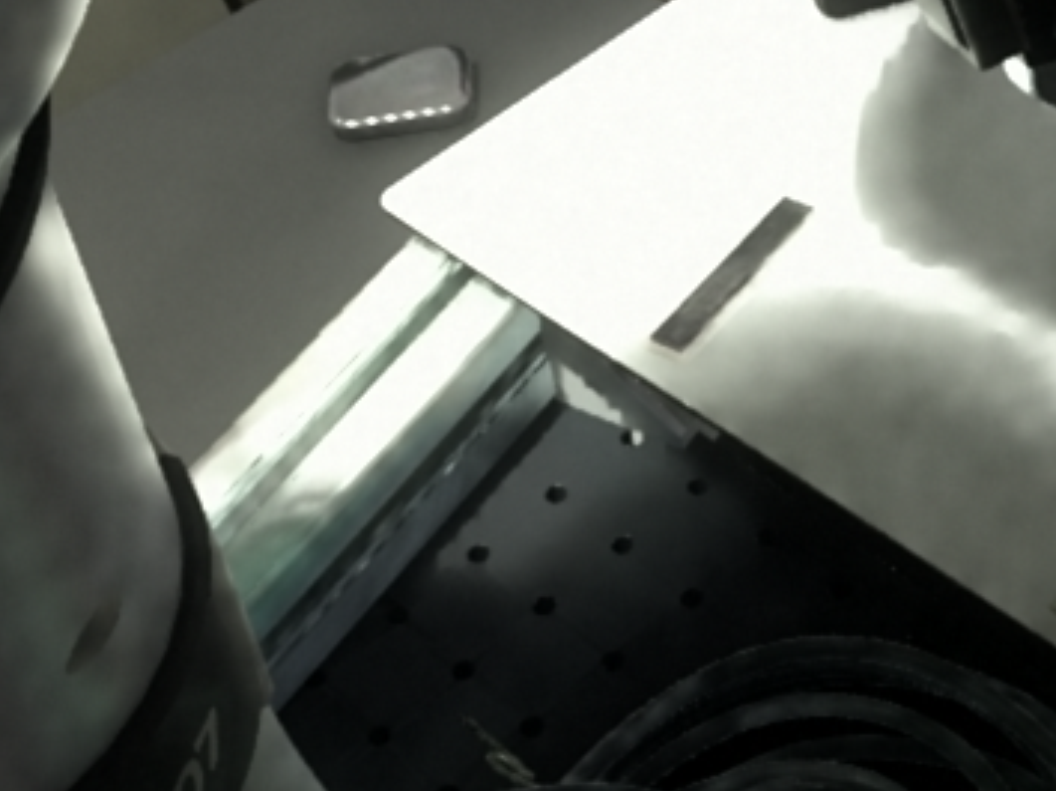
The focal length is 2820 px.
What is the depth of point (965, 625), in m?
0.669
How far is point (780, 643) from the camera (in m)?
0.639
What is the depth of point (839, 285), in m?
0.687
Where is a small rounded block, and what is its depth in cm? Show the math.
Pixel: (434, 102)
Edges: (328, 104), (471, 83)
Span in the image = √((471 − 328)² + (104 − 83)²) = 145 px
True span ≈ 4.2 cm
Distance from the camera = focal length × true span ÷ span in the image = 2820 × 4.2 ÷ 145 = 81.7 cm
